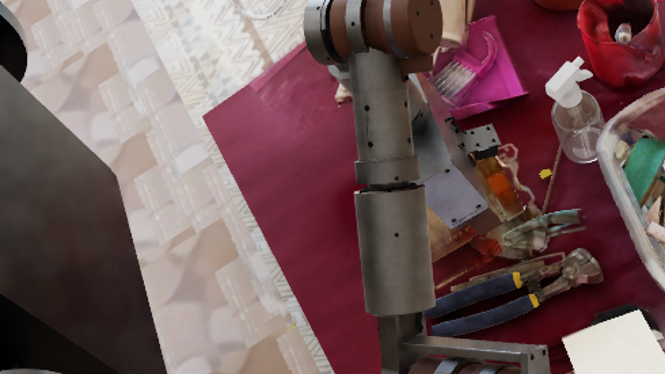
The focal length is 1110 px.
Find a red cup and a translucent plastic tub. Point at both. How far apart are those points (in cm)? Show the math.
Red cup: at (605, 18), depth ≈ 138.9 cm
Translucent plastic tub: at (616, 126), depth ≈ 129.7 cm
Offset across the image ≈ 14.9 cm
Depth offset = 138.9 - 129.7 = 9.2 cm
Distance = sqrt(offset across the image^2 + depth offset^2) = sqrt(14.9^2 + 9.2^2) = 17.5 cm
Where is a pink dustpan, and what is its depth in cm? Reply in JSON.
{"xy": [504, 83], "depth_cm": 144.2}
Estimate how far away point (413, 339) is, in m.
0.916
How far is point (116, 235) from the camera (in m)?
1.034
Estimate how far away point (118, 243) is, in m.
1.031
